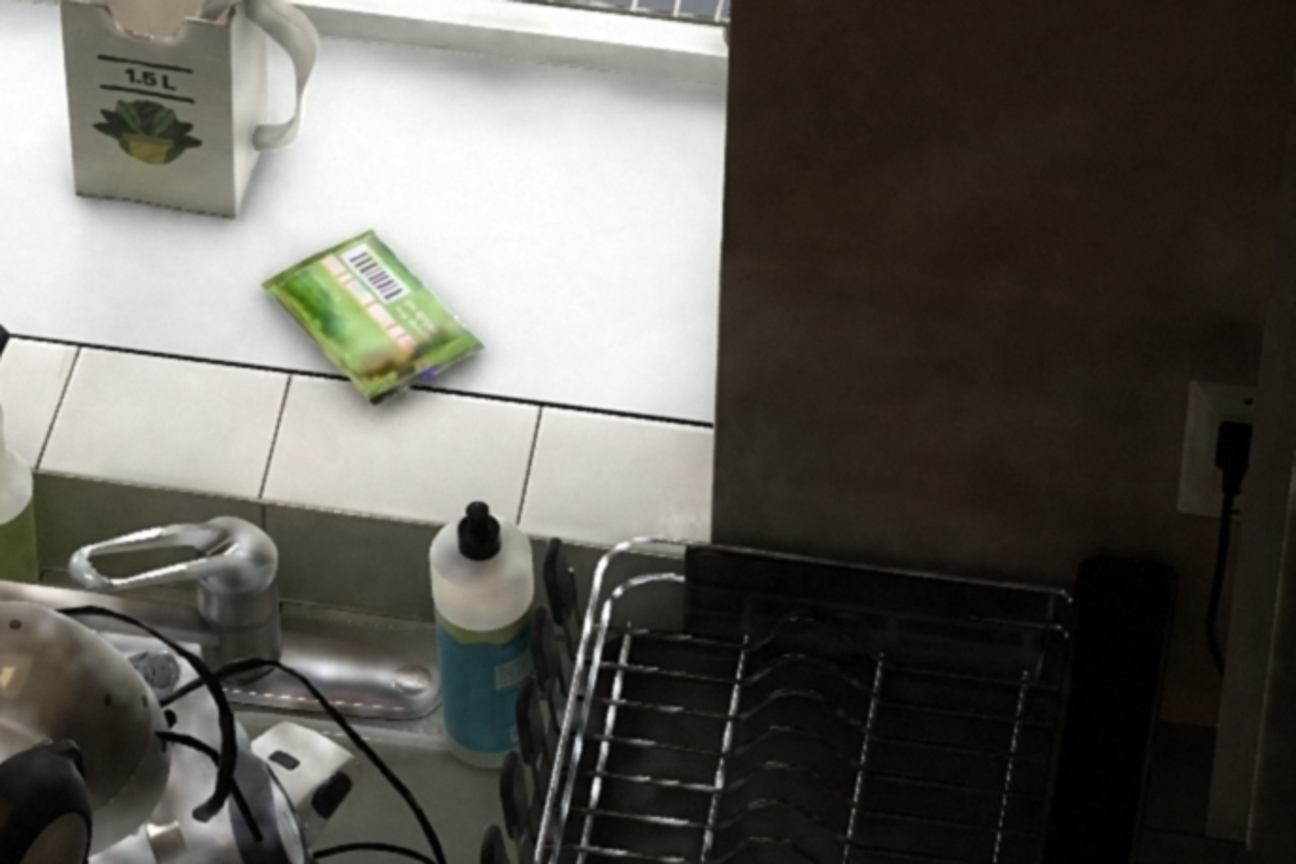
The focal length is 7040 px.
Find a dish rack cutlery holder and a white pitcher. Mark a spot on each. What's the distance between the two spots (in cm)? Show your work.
Dish rack cutlery holder: at (1123, 612), depth: about 430.3 cm
White pitcher: at (172, 72), depth: about 448.0 cm
Gap across the image: about 67.9 cm
Depth gap = 448.0 - 430.3 = 17.7 cm
Straight-line distance = sqrt(gap across the image^2 + depth gap^2) = sqrt(67.9^2 + 17.7^2) = 70.2 cm
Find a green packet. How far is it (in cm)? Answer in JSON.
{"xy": [400, 323], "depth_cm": 447.8}
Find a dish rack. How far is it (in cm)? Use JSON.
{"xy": [921, 610], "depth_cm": 433.4}
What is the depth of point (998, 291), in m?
4.140
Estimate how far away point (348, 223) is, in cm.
456.6
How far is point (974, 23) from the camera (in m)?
3.987
